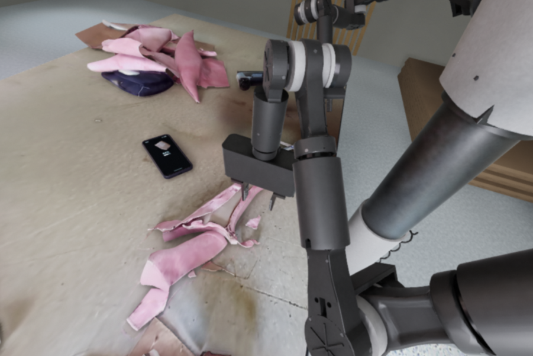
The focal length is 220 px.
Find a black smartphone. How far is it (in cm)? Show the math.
Pixel: (176, 166)
Endpoints: (154, 164), (179, 147)
Apparent span = sqrt((179 - 154)^2 + (164 - 147)^2) = 30 px
Physical span ≈ 8.8 cm
Depth = focal length * physical span / apparent span = 220 * 8.8 / 30 = 64.5 cm
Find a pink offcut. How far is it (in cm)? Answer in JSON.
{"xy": [137, 60], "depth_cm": 80.5}
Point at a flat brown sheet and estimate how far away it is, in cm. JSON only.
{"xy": [91, 36], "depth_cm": 101.5}
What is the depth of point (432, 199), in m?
0.56
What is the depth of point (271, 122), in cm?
31.1
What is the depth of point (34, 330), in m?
0.37
